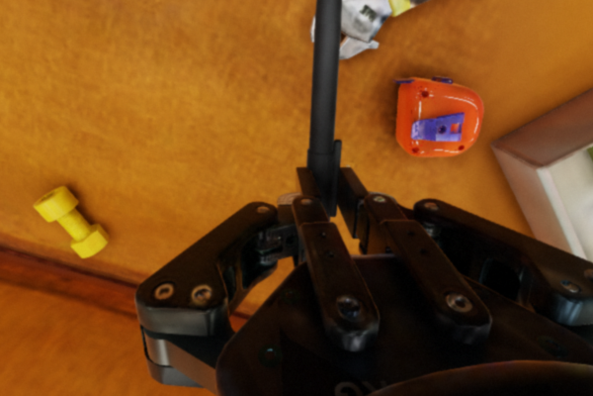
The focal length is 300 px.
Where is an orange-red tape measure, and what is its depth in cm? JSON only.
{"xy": [420, 125], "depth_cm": 21.0}
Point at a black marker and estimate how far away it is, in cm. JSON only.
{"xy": [327, 49], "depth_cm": 13.6}
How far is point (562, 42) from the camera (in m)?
0.219
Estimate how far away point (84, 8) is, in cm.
22.4
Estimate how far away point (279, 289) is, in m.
0.082
